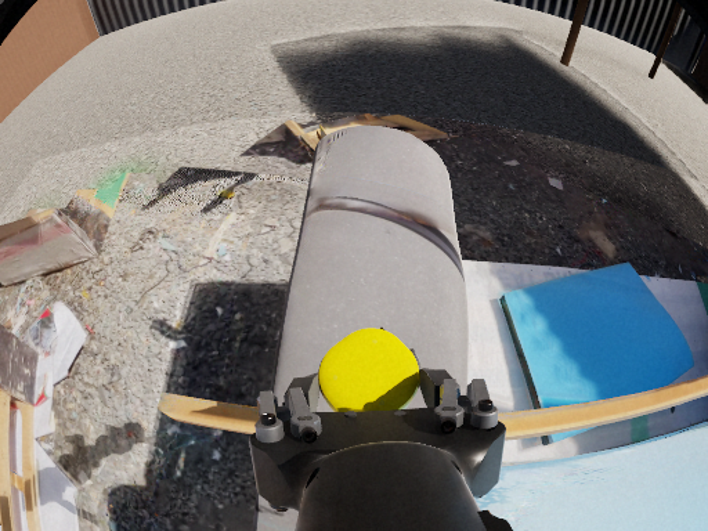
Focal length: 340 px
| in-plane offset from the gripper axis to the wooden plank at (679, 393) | Right 38 cm and down 8 cm. |
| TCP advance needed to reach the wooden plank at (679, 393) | 3 cm. |
